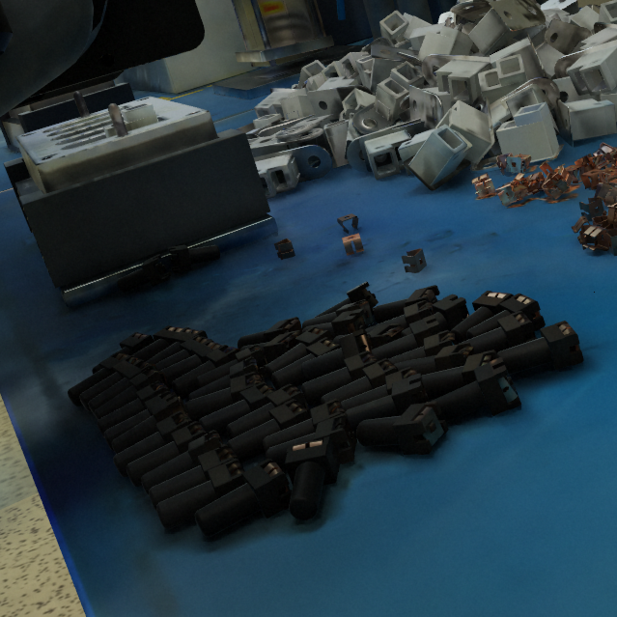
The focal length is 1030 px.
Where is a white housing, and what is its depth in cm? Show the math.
Pixel: (447, 158)
Opposite edges: (420, 181), (462, 136)
Apparent size = sqrt((462 - 420)^2 + (181 - 136)^2) = 62 px
Real size ≈ 3.0 cm
Distance = focal length * real size / apparent size = 1030 * 3.0 / 62 = 49.8 cm
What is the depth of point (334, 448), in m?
0.250
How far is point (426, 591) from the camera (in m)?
0.197
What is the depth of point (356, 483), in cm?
24.2
